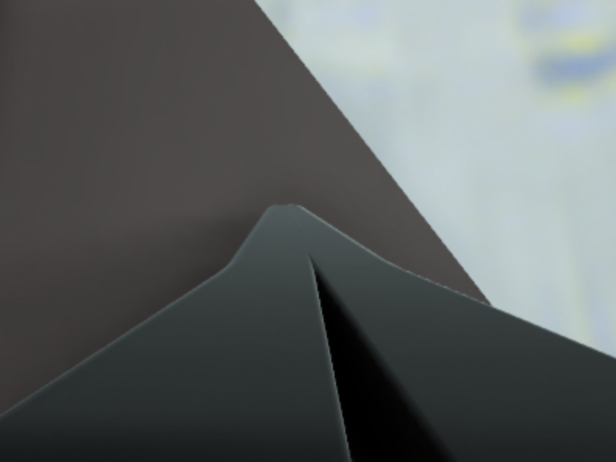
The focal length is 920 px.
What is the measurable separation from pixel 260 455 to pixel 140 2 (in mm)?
107

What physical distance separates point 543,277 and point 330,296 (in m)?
0.06

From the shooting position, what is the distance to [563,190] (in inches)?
5.14

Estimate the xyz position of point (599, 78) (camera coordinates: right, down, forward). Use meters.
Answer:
(0.042, -0.022, 0.138)

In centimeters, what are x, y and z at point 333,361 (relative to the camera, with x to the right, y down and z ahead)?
(0.2, 1.0, 7.0)

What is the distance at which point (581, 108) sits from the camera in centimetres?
13.6

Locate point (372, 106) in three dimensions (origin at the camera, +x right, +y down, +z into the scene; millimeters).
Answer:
(9, -18, 134)

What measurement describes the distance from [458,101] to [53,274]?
0.06 m

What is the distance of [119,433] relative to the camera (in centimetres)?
4.3

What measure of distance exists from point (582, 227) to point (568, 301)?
0.01m

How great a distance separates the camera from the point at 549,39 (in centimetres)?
14.1

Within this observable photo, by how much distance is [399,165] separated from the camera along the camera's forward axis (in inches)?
5.14

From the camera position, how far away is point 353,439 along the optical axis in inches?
2.49

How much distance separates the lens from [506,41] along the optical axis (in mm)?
140

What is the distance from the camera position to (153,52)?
0.13 m

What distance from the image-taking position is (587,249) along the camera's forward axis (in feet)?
0.42
